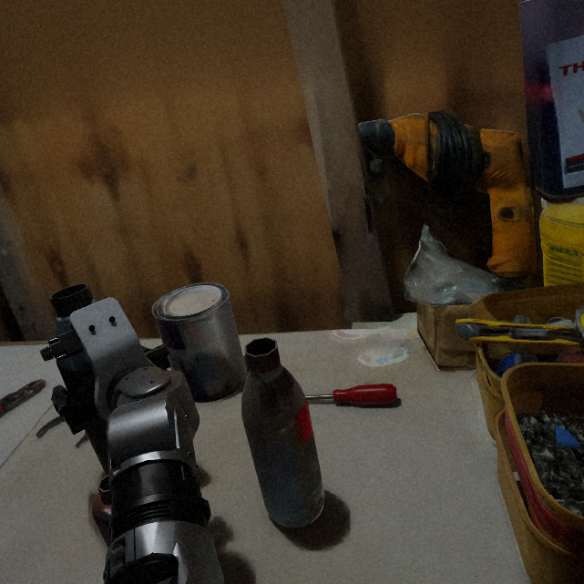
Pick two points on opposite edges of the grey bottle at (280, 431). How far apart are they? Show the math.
True size ≈ 6.0 cm
Edge pixels: (247, 440), (311, 424)
Size in pixels = √((311 − 247)² + (440 − 424)²) = 66 px
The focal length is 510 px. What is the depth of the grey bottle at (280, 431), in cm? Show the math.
Depth = focal length × true size / size in pixels = 510 × 6.0 / 66 = 46.4 cm
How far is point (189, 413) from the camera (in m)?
0.407
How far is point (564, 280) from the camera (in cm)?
64.5
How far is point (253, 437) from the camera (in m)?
0.459
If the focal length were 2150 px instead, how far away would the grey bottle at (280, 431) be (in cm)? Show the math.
Depth = focal length × true size / size in pixels = 2150 × 6.0 / 66 = 195.5 cm
